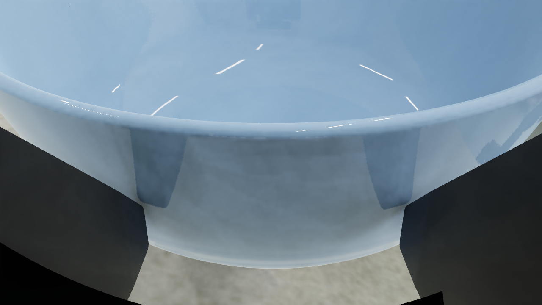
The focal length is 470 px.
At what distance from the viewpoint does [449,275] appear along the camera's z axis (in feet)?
0.273

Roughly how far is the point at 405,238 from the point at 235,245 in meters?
0.041

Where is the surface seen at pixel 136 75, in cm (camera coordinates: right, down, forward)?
(-6.5, -3.7, 22.7)

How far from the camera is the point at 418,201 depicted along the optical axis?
9.8cm

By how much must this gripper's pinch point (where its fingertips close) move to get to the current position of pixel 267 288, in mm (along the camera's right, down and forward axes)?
(-2, 41, 89)

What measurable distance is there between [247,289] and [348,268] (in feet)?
0.177

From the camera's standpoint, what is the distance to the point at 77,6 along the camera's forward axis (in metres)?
0.202

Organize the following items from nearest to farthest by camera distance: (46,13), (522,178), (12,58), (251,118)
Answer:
(522,178) → (12,58) → (46,13) → (251,118)

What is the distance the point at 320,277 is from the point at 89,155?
14.1 centimetres

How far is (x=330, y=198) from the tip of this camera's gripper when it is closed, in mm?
18

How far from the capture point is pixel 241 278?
0.202 metres

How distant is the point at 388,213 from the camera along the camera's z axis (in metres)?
0.110

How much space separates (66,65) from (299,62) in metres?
0.119

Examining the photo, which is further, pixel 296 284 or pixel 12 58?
pixel 296 284

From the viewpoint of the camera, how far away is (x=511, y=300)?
0.210 ft

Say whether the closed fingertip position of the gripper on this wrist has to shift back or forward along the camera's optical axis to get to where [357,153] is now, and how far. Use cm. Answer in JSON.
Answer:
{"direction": "back", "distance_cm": 2.3}

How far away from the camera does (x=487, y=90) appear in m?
0.183

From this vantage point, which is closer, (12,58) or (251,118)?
(12,58)

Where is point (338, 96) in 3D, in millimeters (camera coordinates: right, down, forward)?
(34, -28, 239)

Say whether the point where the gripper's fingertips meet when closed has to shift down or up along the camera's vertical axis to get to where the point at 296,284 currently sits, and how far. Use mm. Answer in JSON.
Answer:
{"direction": "down", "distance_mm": 41}

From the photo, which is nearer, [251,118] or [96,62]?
[96,62]

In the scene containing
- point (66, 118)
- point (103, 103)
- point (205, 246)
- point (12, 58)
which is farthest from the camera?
point (103, 103)

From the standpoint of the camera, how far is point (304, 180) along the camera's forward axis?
0.093 meters

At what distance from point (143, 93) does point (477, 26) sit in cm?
15.3

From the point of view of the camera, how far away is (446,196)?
3.30 inches

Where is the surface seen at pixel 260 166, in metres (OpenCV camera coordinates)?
(-0.002, 0.003, 0.089)

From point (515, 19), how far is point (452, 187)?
12.6cm
